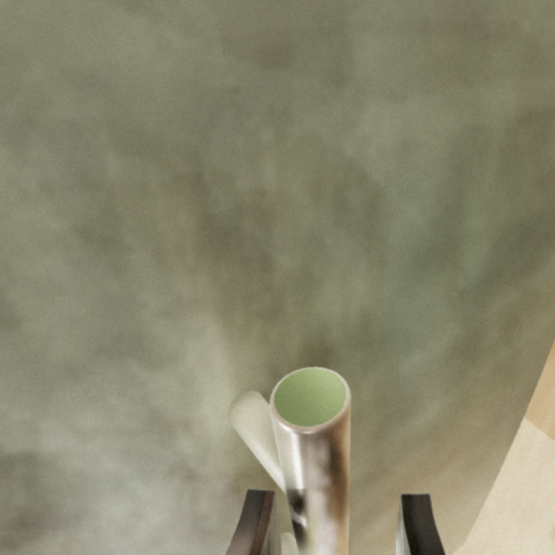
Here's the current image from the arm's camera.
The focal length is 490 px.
range to the surface at [504, 442] (cm):
25.4
depth of the surface at [360, 355] (cm):
12.2
more distant: the surface at [316, 43] or the surface at [183, 436]:
surface at [183, 436]
distance camera to the surface at [224, 299] (cm):
8.9
the surface at [123, 445] distance to camera (cm):
9.1
the surface at [272, 205] distance from lens (cm):
8.5
Euclidean the surface at [272, 205]–the surface at [123, 445] (cm):
5.6
